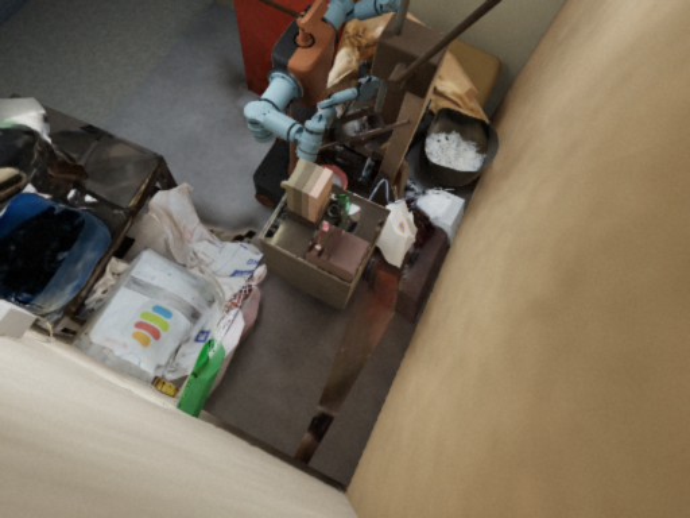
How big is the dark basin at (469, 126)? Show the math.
Real size ≈ 37.7 cm
Edge pixels: (446, 184), (470, 116)
Size in the image = √((470 - 446)² + (184 - 116)²) = 72 px
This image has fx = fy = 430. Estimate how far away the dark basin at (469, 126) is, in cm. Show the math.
Depth = focal length × real size / size in the image = 430 × 37.7 / 72 = 225.2 cm
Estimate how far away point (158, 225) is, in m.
2.26
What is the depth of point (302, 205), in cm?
155.0
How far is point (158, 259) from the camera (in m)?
2.21
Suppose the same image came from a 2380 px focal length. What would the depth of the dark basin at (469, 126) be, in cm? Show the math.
Depth = focal length × real size / size in the image = 2380 × 37.7 / 72 = 1246.2 cm
